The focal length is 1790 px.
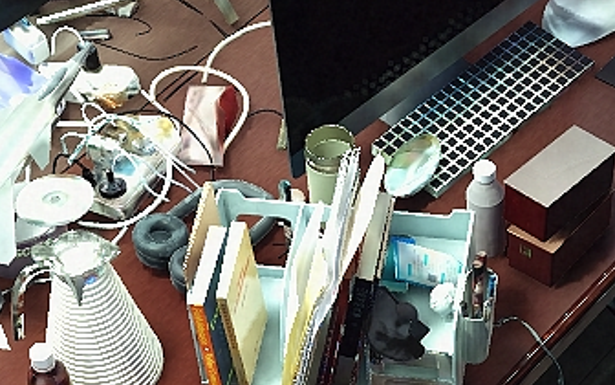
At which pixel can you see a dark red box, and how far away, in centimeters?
[524,253], 256.1 centimeters

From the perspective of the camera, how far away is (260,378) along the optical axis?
2.488m

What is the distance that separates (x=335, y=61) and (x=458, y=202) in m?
0.302

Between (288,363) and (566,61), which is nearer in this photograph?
(288,363)

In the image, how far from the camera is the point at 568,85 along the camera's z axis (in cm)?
283.9

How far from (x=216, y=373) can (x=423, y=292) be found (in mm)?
300

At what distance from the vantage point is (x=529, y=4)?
113.18 inches

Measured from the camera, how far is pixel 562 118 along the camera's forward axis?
110.50 inches

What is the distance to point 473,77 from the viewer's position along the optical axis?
284.8 centimetres

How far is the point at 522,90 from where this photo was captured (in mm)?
2826

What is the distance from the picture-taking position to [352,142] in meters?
2.598

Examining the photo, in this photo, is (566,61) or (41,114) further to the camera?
(566,61)

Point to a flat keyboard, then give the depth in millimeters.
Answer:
(453, 114), 2794 millimeters

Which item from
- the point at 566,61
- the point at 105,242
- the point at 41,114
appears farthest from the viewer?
the point at 566,61

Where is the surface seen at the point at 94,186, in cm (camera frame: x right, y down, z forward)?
(-32.6, -1.0, 272.5)

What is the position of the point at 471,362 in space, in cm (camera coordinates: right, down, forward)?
(21.7, 22.5, 237.7)

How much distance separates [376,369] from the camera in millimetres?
2399

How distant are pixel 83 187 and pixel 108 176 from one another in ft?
0.147

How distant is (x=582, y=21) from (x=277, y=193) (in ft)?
1.987
